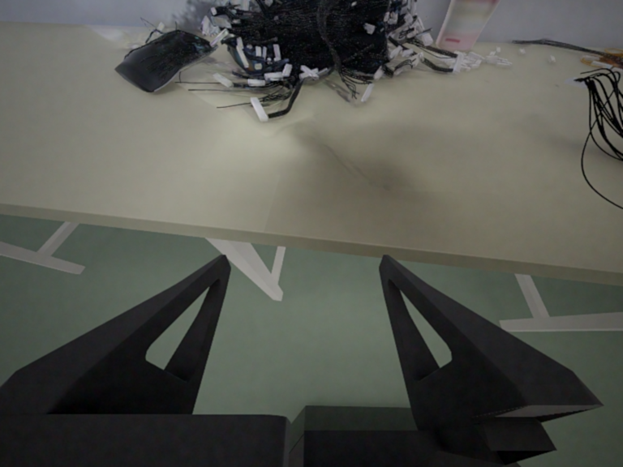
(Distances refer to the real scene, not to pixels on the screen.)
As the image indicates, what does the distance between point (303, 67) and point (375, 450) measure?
418mm

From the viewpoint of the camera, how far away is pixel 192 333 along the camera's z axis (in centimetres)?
9.5

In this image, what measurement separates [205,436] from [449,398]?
0.077m

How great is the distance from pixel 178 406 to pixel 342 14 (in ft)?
1.888

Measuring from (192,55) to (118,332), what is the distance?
0.466 m

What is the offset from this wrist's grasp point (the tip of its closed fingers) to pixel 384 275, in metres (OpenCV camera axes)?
(0.050, 0.008, -0.005)

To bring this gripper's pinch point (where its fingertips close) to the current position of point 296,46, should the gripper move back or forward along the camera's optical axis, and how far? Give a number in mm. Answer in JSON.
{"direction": "forward", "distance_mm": 189}

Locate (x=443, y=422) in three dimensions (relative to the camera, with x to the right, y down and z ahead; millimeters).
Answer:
(49, 70, 67)

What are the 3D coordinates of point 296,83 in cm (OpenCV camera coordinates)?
(-2.5, -25.5, 30.6)

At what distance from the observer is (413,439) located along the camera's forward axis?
68 millimetres

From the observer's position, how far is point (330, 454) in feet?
0.214

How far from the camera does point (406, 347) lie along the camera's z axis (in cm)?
9.2

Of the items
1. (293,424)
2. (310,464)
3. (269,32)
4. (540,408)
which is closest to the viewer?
(540,408)

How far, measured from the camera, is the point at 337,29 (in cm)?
33.7

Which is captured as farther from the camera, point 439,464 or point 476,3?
point 476,3

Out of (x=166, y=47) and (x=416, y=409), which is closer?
(x=416, y=409)

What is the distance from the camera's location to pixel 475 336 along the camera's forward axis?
56 millimetres

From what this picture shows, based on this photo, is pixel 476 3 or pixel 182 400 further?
pixel 476 3

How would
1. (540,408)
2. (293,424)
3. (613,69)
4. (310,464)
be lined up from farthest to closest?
1. (293,424)
2. (613,69)
3. (310,464)
4. (540,408)

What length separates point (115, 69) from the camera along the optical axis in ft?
1.131

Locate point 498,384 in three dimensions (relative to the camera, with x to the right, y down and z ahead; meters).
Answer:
(0.049, 0.039, 0.047)

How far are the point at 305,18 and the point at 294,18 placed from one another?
0.021 meters

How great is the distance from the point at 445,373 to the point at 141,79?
526 millimetres

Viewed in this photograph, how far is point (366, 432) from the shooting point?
69 millimetres

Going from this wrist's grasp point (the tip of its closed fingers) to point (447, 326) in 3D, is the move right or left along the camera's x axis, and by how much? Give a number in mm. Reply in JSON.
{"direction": "right", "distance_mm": 52}

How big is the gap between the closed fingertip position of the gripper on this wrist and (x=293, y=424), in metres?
0.781

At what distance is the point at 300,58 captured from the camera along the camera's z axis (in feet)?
1.002
